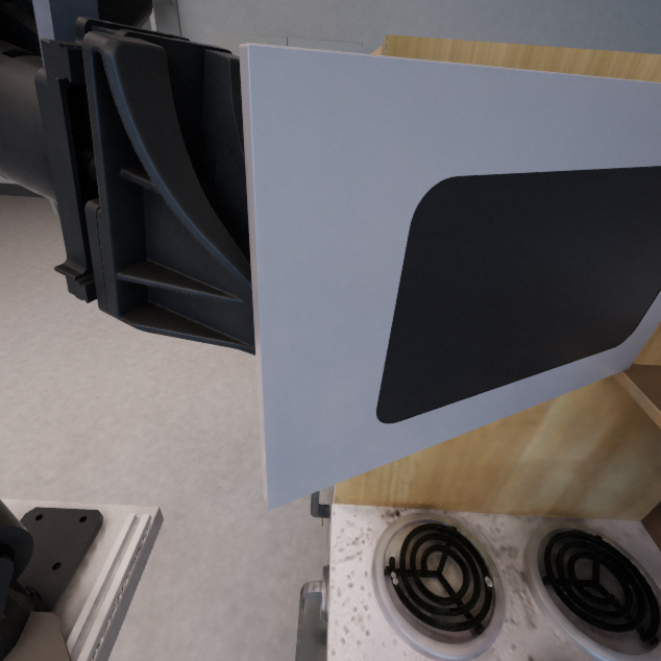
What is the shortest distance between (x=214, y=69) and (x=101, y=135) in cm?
5.8

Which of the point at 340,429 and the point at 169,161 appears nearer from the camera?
the point at 169,161

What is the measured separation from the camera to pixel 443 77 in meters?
0.109

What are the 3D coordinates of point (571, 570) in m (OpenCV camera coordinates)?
(0.253, 0.252, 0.388)

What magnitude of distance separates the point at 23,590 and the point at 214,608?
2.435 ft

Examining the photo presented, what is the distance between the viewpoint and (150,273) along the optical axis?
14.9cm

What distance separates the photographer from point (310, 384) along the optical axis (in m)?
0.155

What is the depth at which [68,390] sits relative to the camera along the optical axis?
4.591ft

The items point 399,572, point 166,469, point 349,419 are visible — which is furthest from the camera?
point 166,469

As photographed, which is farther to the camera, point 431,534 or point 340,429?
point 431,534

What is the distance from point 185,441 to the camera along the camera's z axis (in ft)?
4.069

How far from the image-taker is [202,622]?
839 millimetres

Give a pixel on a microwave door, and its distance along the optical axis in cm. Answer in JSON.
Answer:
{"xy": [369, 276], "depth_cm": 13.8}

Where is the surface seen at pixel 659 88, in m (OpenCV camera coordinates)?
(0.131, -0.097, 0.148)

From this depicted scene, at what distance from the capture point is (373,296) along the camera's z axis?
0.144 meters

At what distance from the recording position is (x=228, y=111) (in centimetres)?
15.1

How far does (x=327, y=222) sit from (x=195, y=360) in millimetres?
1583

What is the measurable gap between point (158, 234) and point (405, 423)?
153 mm
